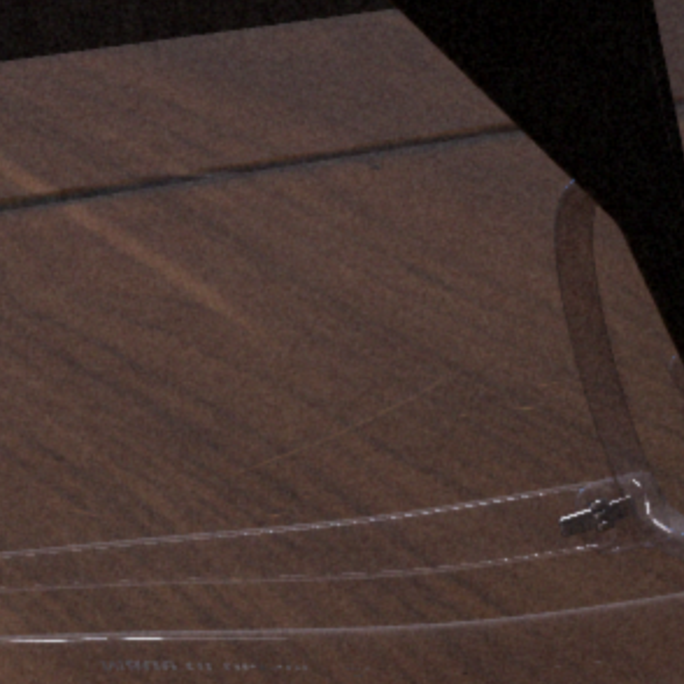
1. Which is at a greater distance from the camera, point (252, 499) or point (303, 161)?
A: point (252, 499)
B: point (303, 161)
B
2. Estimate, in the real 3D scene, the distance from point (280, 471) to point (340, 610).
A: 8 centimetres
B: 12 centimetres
A
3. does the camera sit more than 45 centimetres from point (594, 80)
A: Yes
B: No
B
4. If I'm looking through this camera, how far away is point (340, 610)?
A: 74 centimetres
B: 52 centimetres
B
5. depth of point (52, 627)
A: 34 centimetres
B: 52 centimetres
B
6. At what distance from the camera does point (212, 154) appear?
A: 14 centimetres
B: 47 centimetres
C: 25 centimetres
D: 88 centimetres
D
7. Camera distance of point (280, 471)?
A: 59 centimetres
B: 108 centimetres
A
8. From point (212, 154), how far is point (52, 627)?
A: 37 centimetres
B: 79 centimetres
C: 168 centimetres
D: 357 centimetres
A
